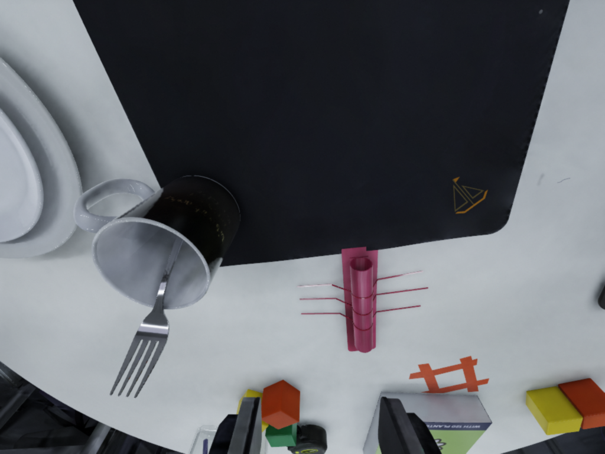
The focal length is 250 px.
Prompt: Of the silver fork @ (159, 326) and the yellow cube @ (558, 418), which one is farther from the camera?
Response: the yellow cube

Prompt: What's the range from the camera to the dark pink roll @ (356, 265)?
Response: 0.309 m

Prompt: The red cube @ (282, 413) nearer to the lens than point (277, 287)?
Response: no

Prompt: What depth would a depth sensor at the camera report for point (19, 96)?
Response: 0.208 m

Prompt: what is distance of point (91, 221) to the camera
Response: 0.189 m

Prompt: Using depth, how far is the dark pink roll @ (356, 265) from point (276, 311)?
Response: 0.139 m

